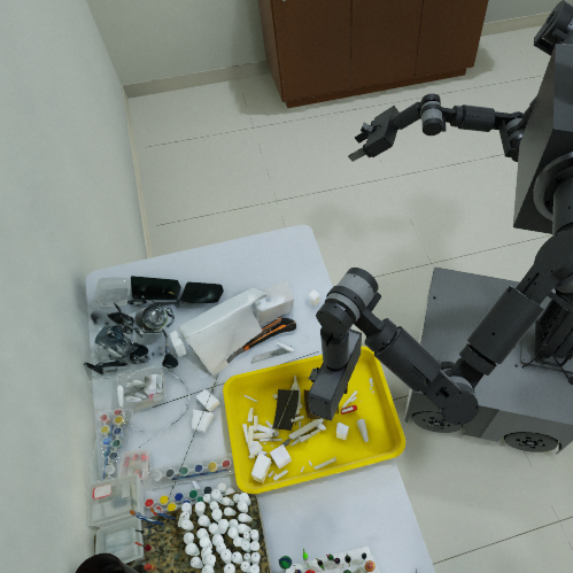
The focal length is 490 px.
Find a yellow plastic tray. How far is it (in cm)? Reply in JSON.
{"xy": [365, 381], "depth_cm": 113.7}
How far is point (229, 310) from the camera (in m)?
1.128
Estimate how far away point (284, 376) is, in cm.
112.9
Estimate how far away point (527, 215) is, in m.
1.052
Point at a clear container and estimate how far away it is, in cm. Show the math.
Location: (129, 400)
Edge pixels: (138, 372), (145, 408)
Apparent span = sqrt((145 - 138)^2 + (408 - 372)^2) = 37 px
Real span ≈ 8.5 cm
Depth = focal length * real span / apparent span = 490 * 8.5 / 37 = 112.6 cm
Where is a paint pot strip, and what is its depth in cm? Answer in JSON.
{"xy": [210, 467], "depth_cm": 101.4}
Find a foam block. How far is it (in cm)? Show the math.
Location: (265, 312)
Edge pixels: (256, 309), (292, 295)
Apparent span = sqrt((292 - 256)^2 + (309 - 295)^2) = 39 px
Real span ≈ 9.4 cm
Depth = focal length * real span / apparent span = 490 * 9.4 / 39 = 118.1 cm
